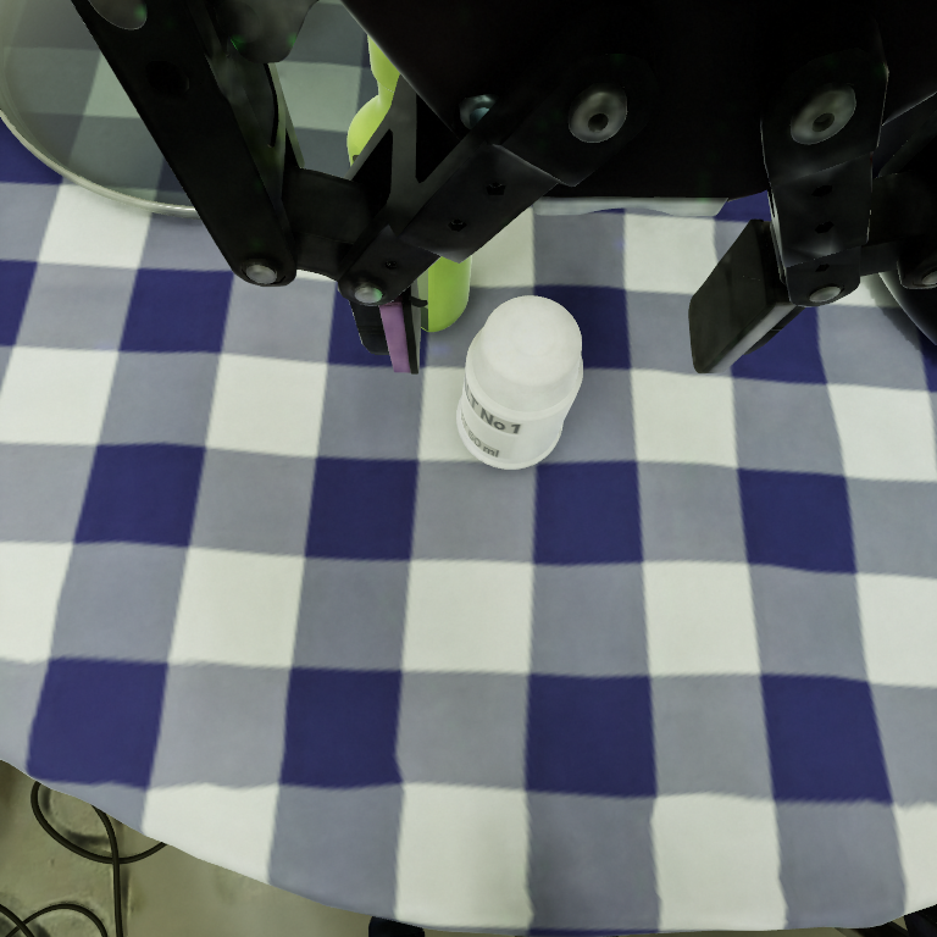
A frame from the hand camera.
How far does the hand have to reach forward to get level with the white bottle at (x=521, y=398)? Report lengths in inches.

0.6 inches.

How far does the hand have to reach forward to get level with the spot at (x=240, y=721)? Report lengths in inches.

2.9 inches.

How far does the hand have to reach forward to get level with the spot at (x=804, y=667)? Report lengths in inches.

3.0 inches.

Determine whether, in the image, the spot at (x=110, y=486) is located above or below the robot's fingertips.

Below.

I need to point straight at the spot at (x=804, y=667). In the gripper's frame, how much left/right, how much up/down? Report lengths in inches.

4.2 inches to the right, 3.5 inches down.

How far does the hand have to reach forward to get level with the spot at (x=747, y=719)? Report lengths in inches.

3.0 inches.

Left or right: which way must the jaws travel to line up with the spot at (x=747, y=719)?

Right.

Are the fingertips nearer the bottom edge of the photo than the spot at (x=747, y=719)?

No.

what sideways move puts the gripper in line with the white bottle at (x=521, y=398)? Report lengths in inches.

0.3 inches to the left.

